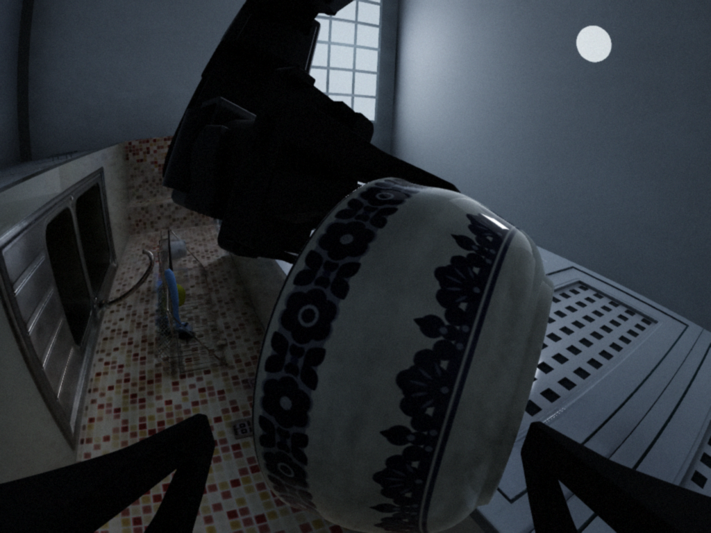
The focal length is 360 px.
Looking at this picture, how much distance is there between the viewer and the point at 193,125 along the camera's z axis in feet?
0.695

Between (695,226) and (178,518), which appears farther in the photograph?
(695,226)

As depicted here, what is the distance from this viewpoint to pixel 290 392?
0.090 meters

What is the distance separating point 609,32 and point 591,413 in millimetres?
1666

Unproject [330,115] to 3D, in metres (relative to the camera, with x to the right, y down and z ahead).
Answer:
(-0.015, -0.091, 0.205)

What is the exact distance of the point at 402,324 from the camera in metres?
0.086

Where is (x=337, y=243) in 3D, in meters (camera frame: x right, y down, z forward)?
(-0.005, -0.007, 0.102)

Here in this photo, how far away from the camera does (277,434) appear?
9.2 cm

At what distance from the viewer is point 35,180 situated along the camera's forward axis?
0.618 metres

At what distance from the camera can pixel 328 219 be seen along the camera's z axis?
10.8 cm

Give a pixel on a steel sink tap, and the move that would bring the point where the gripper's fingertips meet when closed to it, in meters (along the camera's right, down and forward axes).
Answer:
(97, 305), offset (-0.922, 0.088, 0.964)

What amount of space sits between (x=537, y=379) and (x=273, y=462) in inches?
21.24

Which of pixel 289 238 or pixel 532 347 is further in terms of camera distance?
pixel 289 238

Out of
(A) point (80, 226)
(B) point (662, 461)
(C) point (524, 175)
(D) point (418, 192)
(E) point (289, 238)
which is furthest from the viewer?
(C) point (524, 175)

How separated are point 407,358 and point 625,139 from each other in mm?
1732

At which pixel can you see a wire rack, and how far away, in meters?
(167, 307), 0.863 meters

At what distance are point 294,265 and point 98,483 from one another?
7.4 cm

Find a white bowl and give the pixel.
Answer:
(372, 322)

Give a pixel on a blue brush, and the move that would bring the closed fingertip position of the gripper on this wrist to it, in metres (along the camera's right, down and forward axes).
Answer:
[170, 277], offset (-0.549, -0.018, 0.877)

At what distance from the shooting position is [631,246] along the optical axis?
1.286 meters

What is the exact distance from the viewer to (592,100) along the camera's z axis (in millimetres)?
1314
